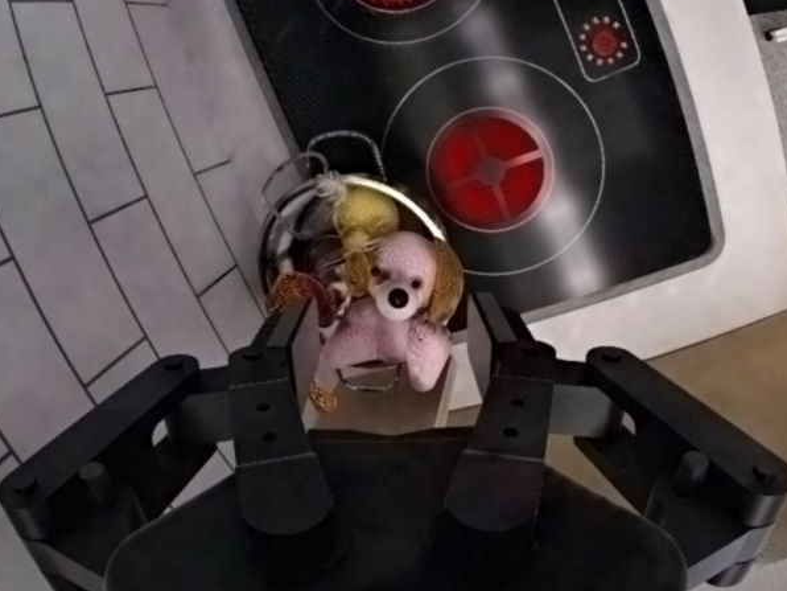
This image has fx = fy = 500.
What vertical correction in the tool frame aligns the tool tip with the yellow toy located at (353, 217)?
Up 0.8 inches.
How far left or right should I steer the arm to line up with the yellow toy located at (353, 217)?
Left 0.7 inches.
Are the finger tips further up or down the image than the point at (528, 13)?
Down.
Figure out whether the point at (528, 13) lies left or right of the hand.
Right.
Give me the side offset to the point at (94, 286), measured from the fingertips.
Left 4.3 inches.
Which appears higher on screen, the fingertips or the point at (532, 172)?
The point at (532, 172).
